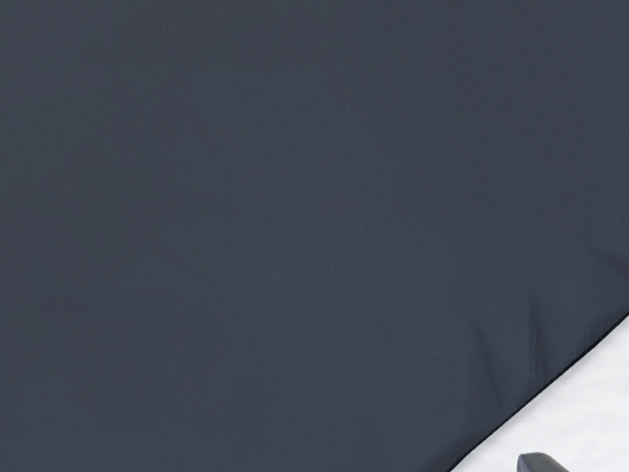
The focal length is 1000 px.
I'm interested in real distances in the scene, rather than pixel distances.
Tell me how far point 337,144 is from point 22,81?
7.0 centimetres

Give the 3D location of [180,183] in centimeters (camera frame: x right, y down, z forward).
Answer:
(-2.8, -1.1, 21.5)

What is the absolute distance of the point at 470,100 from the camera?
214 mm

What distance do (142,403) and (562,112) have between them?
0.352 ft

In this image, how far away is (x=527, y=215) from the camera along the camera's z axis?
20.9 cm

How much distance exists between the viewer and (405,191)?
21.2 centimetres

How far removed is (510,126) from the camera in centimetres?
21.3

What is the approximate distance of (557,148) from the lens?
0.211 meters

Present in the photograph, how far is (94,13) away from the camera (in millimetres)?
223

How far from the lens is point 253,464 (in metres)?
0.205

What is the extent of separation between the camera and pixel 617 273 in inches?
8.20

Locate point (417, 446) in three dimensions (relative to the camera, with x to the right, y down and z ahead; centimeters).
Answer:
(2.1, 4.3, 20.4)

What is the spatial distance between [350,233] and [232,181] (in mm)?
28

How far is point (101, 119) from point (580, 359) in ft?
0.381

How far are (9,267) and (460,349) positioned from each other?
0.096 metres

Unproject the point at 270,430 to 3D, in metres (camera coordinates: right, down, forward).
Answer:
(-0.009, 0.040, 0.206)

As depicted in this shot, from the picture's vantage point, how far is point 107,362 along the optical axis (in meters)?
0.210

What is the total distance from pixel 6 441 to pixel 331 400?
0.067m
